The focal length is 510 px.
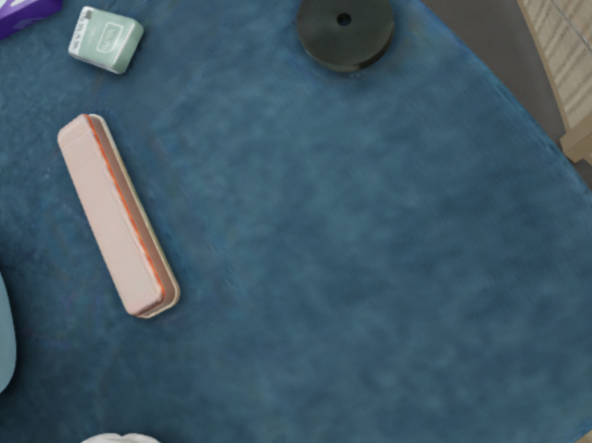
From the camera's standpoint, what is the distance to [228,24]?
43.4 centimetres

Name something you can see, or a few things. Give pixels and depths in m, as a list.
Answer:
- dark grey disc (315, 30): 0.399 m
- pink case (126, 253): 0.414 m

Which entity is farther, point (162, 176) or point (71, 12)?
point (71, 12)

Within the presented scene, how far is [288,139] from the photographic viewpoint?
1.366 ft

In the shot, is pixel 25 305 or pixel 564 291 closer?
pixel 564 291

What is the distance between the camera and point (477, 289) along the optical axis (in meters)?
0.377

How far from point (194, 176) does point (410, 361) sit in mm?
237

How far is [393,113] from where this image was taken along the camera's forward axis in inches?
15.69

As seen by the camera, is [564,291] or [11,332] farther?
[11,332]

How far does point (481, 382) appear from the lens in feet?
1.219

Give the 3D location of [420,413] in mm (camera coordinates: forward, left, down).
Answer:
(380, -103, 152)

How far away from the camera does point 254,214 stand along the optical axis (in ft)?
1.376

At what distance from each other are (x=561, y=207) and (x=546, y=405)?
0.503 feet

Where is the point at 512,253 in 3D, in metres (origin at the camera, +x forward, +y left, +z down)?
(0.373, -0.169, 0.027)

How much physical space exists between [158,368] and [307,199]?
0.199 meters

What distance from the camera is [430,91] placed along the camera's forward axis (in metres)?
0.393

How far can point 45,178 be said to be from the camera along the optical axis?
0.469 meters

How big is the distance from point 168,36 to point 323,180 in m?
0.203
